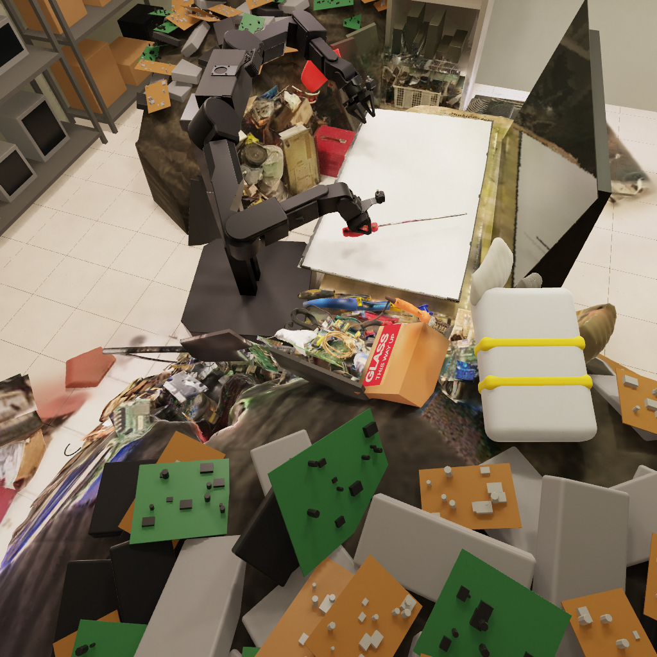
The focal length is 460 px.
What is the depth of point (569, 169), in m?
1.120
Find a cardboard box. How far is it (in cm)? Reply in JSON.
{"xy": [404, 369], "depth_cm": 95.7}
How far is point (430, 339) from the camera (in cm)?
99.5
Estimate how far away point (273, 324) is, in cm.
219.0
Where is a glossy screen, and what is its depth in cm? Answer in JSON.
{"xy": [527, 202], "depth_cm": 133.5}
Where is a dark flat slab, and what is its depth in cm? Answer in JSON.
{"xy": [228, 342], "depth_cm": 118.6}
